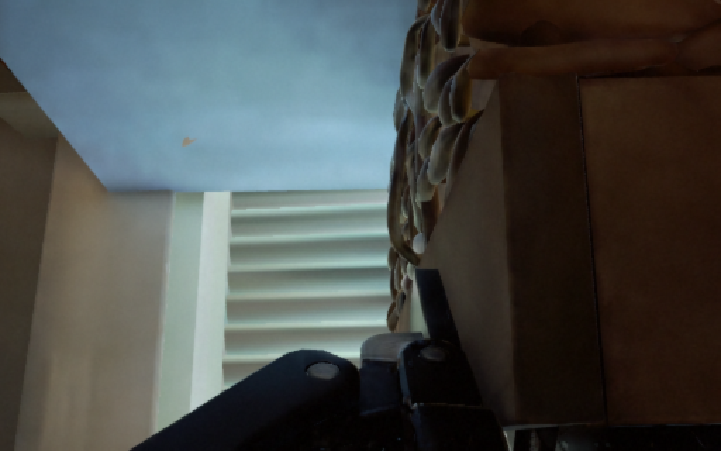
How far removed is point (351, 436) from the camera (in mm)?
118

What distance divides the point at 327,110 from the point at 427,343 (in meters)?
0.290

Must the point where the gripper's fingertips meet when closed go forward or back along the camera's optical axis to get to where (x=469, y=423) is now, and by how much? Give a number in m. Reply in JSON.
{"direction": "back", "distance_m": 0.073}

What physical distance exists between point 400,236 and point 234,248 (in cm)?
30.8

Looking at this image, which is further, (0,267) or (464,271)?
(0,267)

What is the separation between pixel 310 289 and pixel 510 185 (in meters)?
0.406

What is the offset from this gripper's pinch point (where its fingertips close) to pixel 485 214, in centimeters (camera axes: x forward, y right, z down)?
(-6.0, -0.5, -2.1)

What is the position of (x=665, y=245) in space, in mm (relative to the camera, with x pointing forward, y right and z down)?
(98, 38, 3)

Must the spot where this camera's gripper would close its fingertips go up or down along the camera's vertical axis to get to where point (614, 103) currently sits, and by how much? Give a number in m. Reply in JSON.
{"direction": "up", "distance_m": 0.035}

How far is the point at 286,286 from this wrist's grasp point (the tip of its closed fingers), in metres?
0.336

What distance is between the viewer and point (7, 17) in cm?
32.8

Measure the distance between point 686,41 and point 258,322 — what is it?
1.364 feet

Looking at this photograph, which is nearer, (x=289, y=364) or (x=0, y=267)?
(x=289, y=364)

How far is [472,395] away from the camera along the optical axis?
0.376 feet

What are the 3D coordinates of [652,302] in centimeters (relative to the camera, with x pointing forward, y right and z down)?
(9.6, 3.6, 0.9)

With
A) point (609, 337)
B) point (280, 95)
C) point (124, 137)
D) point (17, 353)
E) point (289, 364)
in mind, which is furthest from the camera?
point (17, 353)

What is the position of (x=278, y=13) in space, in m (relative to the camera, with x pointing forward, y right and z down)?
(0.321, -0.034, -0.087)

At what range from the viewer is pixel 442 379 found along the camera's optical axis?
11.9 centimetres

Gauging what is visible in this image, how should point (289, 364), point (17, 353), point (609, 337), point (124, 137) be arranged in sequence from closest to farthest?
point (609, 337), point (289, 364), point (124, 137), point (17, 353)

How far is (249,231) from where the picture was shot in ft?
1.691

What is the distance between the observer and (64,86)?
0.382 m

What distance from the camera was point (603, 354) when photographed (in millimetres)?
94

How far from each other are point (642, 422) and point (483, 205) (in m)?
0.037

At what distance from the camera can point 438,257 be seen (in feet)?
0.547

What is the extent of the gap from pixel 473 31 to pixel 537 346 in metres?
0.048

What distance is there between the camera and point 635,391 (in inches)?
3.66

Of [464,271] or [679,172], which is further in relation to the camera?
[464,271]
